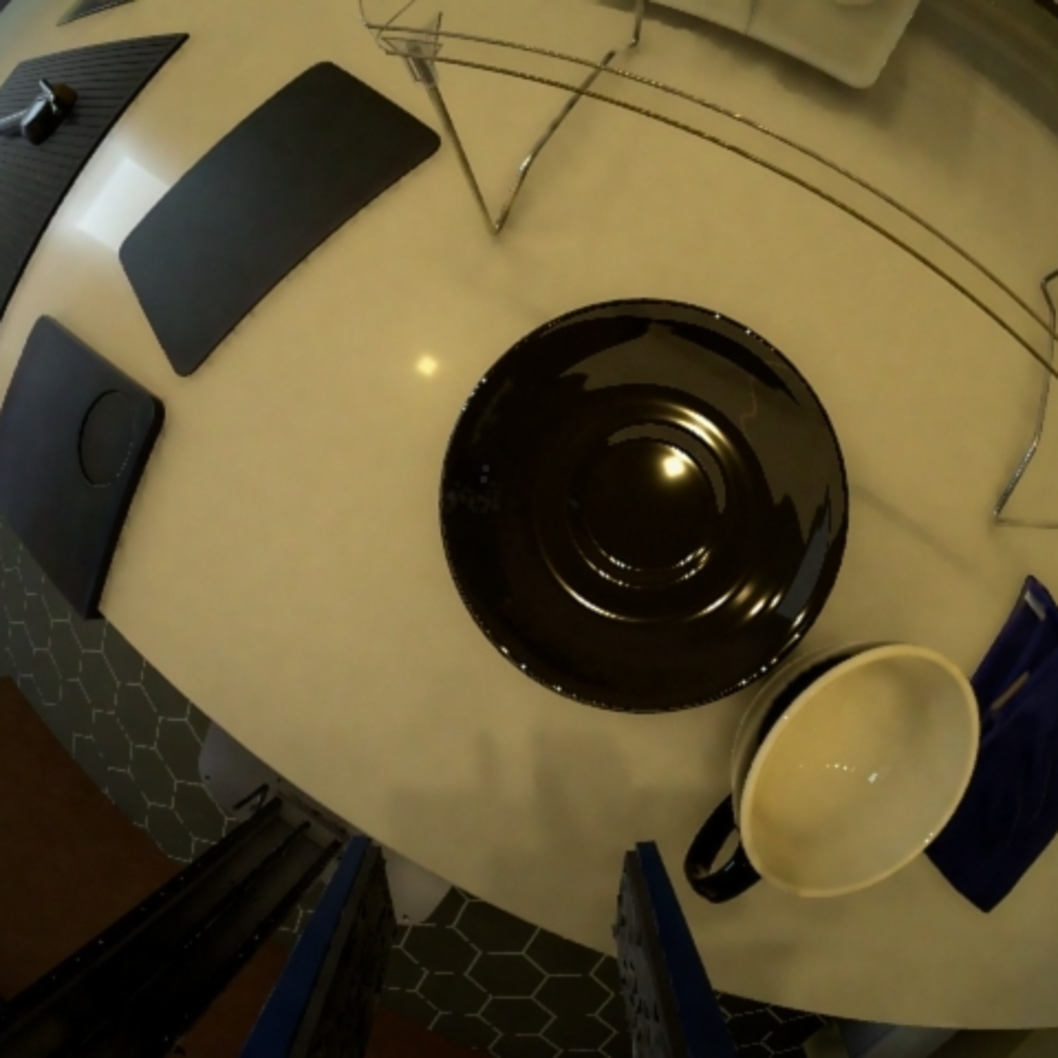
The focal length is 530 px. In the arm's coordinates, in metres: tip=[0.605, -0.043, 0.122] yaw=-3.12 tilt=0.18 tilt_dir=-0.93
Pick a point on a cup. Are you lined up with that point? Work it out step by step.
Cup: pixel (856, 774)
Where the gripper would land: (551, 694)
Error right in the image ≈ 0.144 m
Error up in the image ≈ -0.041 m
Image right, in the arm's axes = (cos(yaw), sin(yaw)) = (cos(-3.12), sin(-3.12)) = (-1.000, -0.022)
Image up, in the arm's axes = (-sin(yaw), cos(yaw)) = (0.022, -1.000)
Move = error right · image right + error up · image up = 0.144 · (-1.000, -0.022) + (-0.041) · (0.022, -1.000) = (-0.145, 0.038) m
Goal = tip + move = (0.605, -0.043) + (-0.145, 0.038) = (0.460, -0.005) m
Length of the move = √((-0.145)² + 0.038²) = 0.150 m
Lined up (within 0.02 m)? 0.150 ≥ 0.02, so no
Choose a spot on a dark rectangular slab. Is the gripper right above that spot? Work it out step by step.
Dark rectangular slab: pixel (78, 400)
Where the gripper would land: (551, 694)
Error right in the image ≈ -0.299 m
Error up in the image ≈ 0.154 m
Image right, in the arm's axes = (cos(yaw), sin(yaw)) = (cos(-3.12), sin(-3.12)) = (-1.000, -0.022)
Image up, in the arm's axes = (-sin(yaw), cos(yaw)) = (0.022, -1.000)
Move = error right · image right + error up · image up = -0.299 · (-1.000, -0.022) + 0.154 · (0.022, -1.000) = (0.302, -0.147) m
Goal = tip + move = (0.605, -0.043) + (0.302, -0.147) = (0.907, -0.190) m
Length of the move = √(0.302² + (-0.147)²) = 0.336 m
Lined up (within 0.02 m)? 0.336 ≥ 0.02, so no
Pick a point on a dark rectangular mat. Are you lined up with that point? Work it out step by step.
Dark rectangular mat: pixel (316, 142)
Where the gripper would land: (551, 694)
Error right in the image ≈ -0.138 m
Error up in the image ≈ 0.302 m
Image right, in the arm's axes = (cos(yaw), sin(yaw)) = (cos(-3.12), sin(-3.12)) = (-1.000, -0.022)
Image up, in the arm's axes = (-sin(yaw), cos(yaw)) = (0.022, -1.000)
Move = error right · image right + error up · image up = -0.138 · (-1.000, -0.022) + 0.302 · (0.022, -1.000) = (0.145, -0.299) m
Goal = tip + move = (0.605, -0.043) + (0.145, -0.299) = (0.750, -0.342) m
Length of the move = √(0.145² + (-0.299)²) = 0.332 m
Lined up (within 0.02 m)? 0.332 ≥ 0.02, so no
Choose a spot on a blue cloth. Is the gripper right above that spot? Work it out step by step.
Blue cloth: pixel (1045, 752)
Where the gripper would land: (551, 694)
Error right in the image ≈ 0.286 m
Error up in the image ≈ -0.053 m
Image right, in the arm's axes = (cos(yaw), sin(yaw)) = (cos(-3.12), sin(-3.12)) = (-1.000, -0.022)
Image up, in the arm's axes = (-sin(yaw), cos(yaw)) = (0.022, -1.000)
Move = error right · image right + error up · image up = 0.286 · (-1.000, -0.022) + (-0.053) · (0.022, -1.000) = (-0.287, 0.047) m
Goal = tip + move = (0.605, -0.043) + (-0.287, 0.047) = (0.318, 0.004) m
Length of the move = √((-0.287)² + 0.047²) = 0.291 m
Lined up (within 0.02 m)? 0.291 ≥ 0.02, so no
